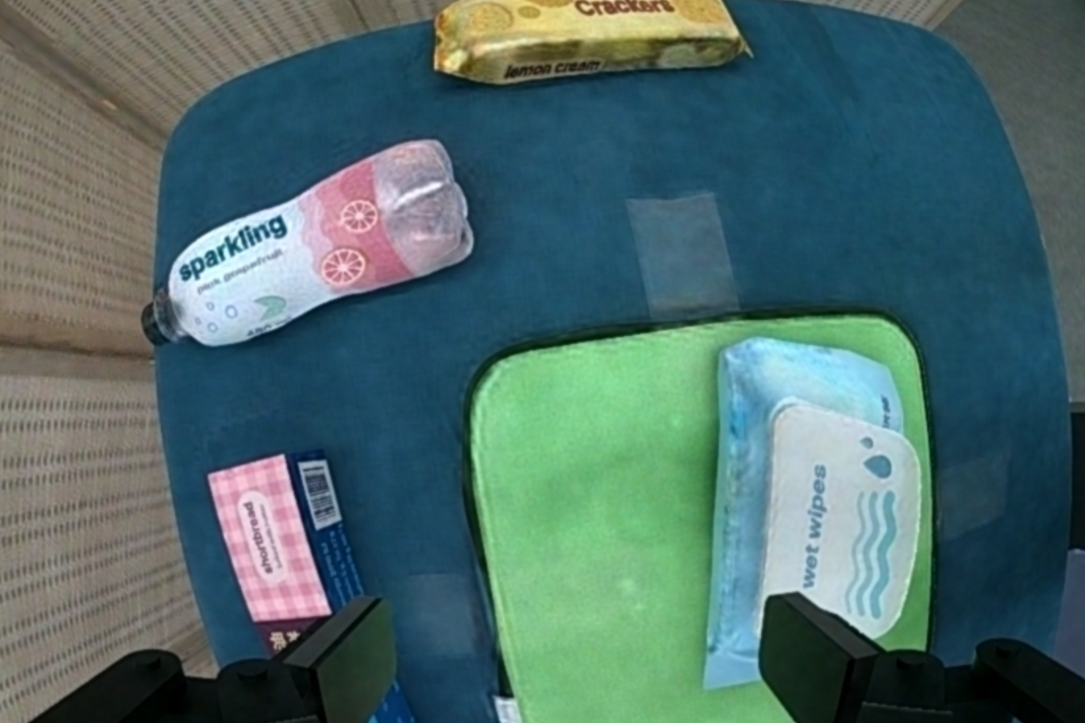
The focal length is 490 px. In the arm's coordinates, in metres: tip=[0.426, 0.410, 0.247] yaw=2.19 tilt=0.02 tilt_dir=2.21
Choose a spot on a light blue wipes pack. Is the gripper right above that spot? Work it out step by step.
Light blue wipes pack: at (797, 468)
Spot straight below the gripper: (565, 505)
Gap right in the image ≈ 0.111 m
Gap up in the image ≈ 0.023 m
Image right, in the arm's axes = (cos(yaw), sin(yaw)) = (cos(2.19), sin(2.19)) = (-0.580, 0.814)
Image up, in the arm's axes = (-sin(yaw), cos(yaw)) = (-0.814, -0.580)
Move = gap right × image right + gap up × image up = 0.111 × (-0.580, 0.814) + 0.023 × (-0.814, -0.580) = (-0.083, 0.077) m
Goal = tip + move = (0.426, 0.410) + (-0.083, 0.077) = (0.343, 0.487) m
Length of the move = √((-0.083)² + 0.077²) = 0.113 m
Lined up (within 0.02 m)? 0.113 ≥ 0.02, so no
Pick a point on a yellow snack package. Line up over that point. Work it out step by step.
Yellow snack package: at (589, 37)
Spot straight below the gripper: (565, 505)
Gap right in the image ≈ 0.013 m
Gap up in the image ≈ 0.263 m
Image right, in the arm's axes = (cos(yaw), sin(yaw)) = (cos(2.19), sin(2.19)) = (-0.580, 0.814)
Image up, in the arm's axes = (-sin(yaw), cos(yaw)) = (-0.814, -0.580)
Move = gap right × image right + gap up × image up = 0.013 × (-0.580, 0.814) + 0.263 × (-0.814, -0.580) = (-0.222, -0.142) m
Goal = tip + move = (0.426, 0.410) + (-0.222, -0.142) = (0.204, 0.268) m
Length of the move = √((-0.222)² + (-0.142)²) = 0.264 m
Lined up already (within 0.02 m)? 0.264 ≥ 0.02, so no
